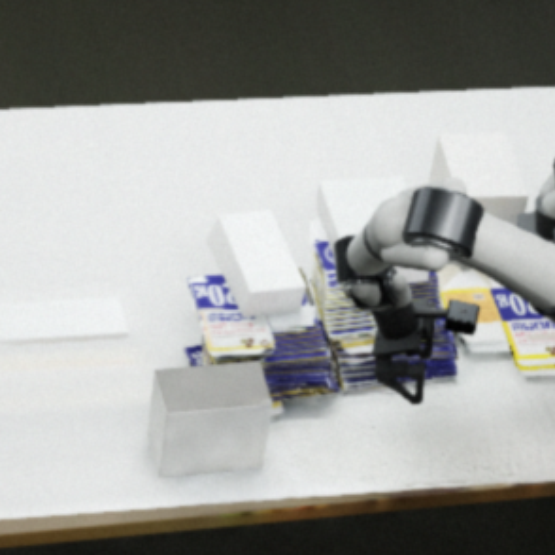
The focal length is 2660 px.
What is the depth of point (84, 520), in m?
3.627
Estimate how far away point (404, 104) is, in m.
4.341
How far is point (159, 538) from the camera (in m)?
4.639
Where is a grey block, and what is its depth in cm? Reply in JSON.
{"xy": [216, 429], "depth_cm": 364.5}
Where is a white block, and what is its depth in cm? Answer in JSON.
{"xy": [276, 285], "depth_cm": 377.0}
